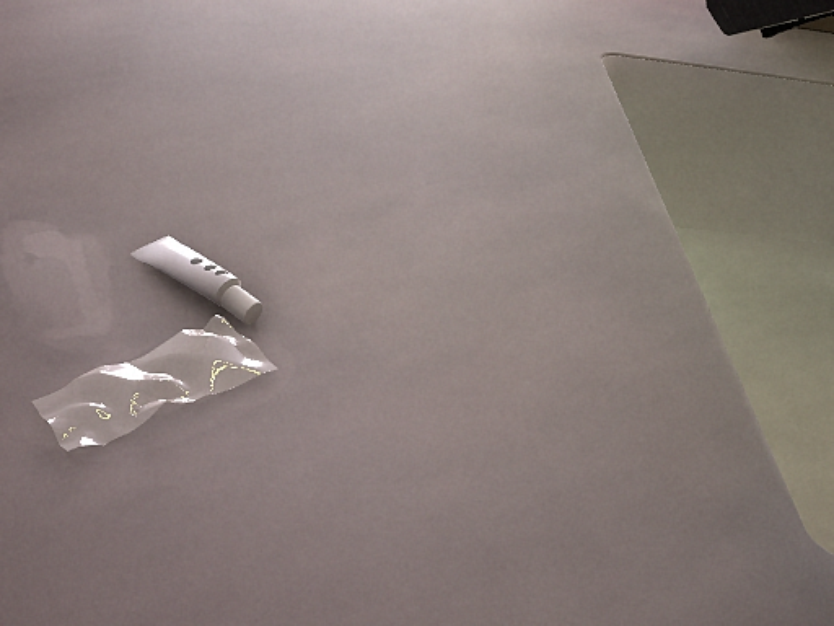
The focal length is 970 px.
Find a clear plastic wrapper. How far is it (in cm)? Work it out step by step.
Location: (217, 354)
Edges: (52, 427), (250, 340)
Apparent span = sqrt((250 - 52)**2 + (427 - 340)**2) = 216 px
Physical span ~ 7.0 cm
Distance from the camera = focal length * physical span / apparent span = 970 * 7.0 / 216 = 31.4 cm
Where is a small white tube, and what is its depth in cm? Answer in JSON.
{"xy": [196, 269], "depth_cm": 34.3}
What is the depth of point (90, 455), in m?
0.285
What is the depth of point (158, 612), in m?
0.252
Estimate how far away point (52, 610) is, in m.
0.247
